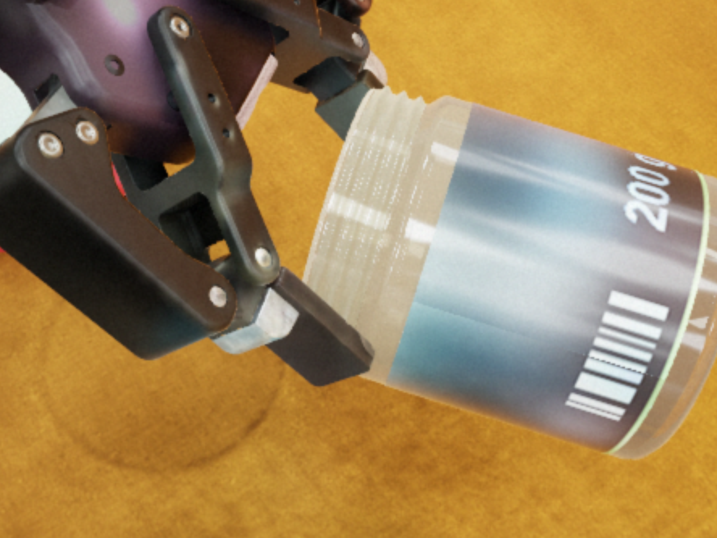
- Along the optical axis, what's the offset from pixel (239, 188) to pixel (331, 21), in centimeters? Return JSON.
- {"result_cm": 5.0}
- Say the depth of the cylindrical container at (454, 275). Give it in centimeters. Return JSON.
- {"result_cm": 22.3}
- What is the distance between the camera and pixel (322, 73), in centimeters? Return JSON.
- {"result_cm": 28.1}
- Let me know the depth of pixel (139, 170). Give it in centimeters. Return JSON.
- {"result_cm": 23.1}
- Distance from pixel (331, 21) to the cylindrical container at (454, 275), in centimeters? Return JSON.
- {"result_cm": 9.2}
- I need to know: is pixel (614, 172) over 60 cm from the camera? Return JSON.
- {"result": false}
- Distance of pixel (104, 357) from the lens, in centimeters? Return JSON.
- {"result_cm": 34.6}
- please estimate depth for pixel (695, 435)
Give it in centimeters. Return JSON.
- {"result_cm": 32.4}
